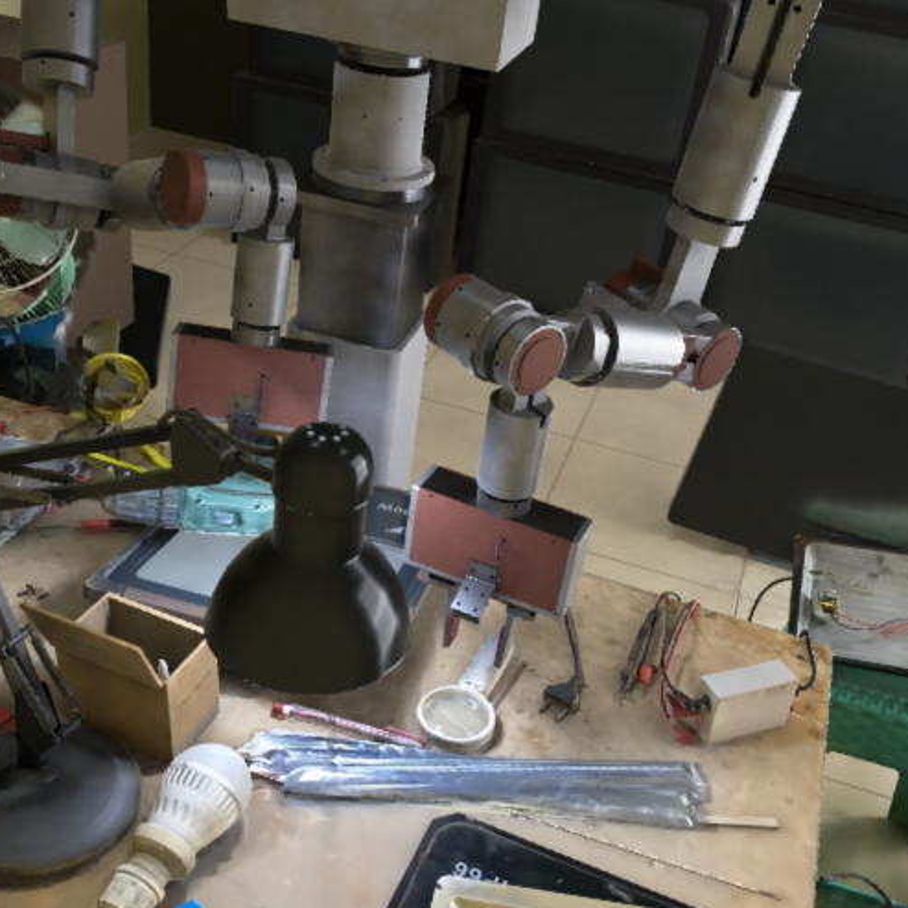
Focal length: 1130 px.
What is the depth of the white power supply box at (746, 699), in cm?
113.0
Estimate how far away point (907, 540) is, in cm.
243.1
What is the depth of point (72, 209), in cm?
121.3
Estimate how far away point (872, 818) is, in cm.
197.2
